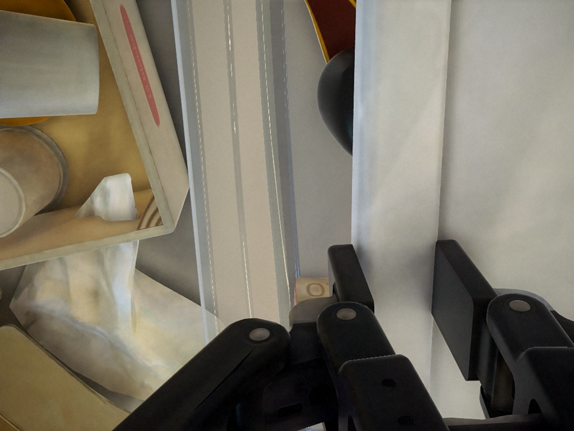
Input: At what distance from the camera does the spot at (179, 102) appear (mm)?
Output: 300 mm
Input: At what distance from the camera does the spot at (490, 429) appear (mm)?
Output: 95 mm
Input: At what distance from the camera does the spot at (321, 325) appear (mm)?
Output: 122 mm
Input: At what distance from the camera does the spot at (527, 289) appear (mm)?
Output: 176 mm
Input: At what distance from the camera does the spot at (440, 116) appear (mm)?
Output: 151 mm
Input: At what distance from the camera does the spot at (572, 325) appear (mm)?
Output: 127 mm
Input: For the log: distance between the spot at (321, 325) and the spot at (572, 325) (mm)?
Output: 54 mm
